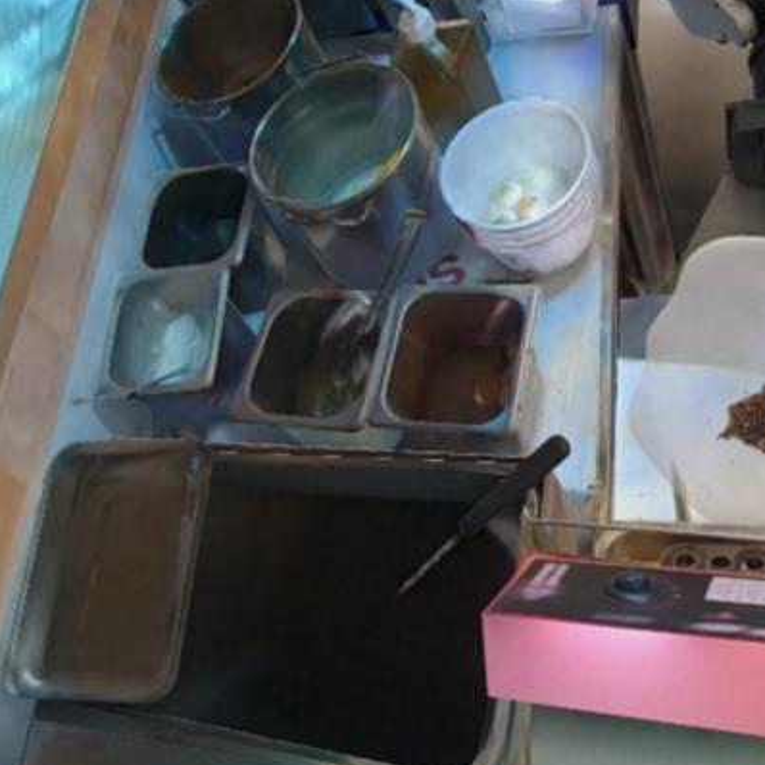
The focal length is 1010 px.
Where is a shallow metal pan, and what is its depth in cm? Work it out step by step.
Location: (150, 496)
Edges: (85, 701), (129, 440)
Span in the image = √((129 - 85)² + (701 - 440)²) = 265 px
Real span ≈ 27.9 cm
Depth = focal length × real span / span in the image = 1010 × 27.9 / 265 = 106.3 cm
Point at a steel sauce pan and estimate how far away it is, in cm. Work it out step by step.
Location: (473, 362)
Edges: (380, 363), (539, 371)
Span in the image = √((539 - 380)² + (371 - 363)²) = 159 px
Real span ≈ 17.8 cm
Depth = focal length × real span / span in the image = 1010 × 17.8 / 159 = 113.1 cm
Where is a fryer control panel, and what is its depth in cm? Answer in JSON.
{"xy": [629, 633], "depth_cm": 59.8}
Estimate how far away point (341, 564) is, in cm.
105.6
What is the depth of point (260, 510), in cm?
112.4
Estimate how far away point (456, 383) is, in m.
1.151
